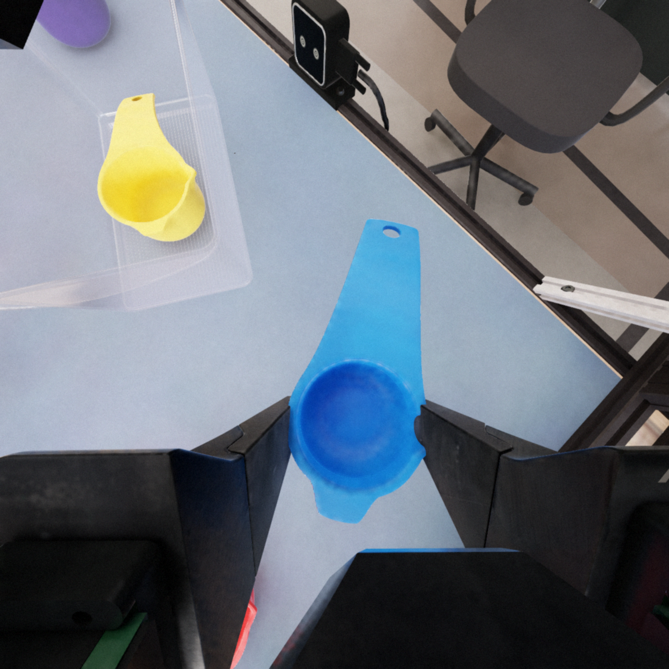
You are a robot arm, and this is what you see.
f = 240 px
Need depth of the surface at (432, 470) from the camera. I need it in cm. Digits only. 8.5
What distance is the yellow measuring cup @ (142, 165) from the camera at, in cm? Digits only. 20.8
distance camera the surface at (18, 427)
I need it in cm. Digits only. 21.1
Judging from the image, how far is the surface at (321, 188) from the yellow measuring cup @ (142, 165), in cm? Digits only. 15.7
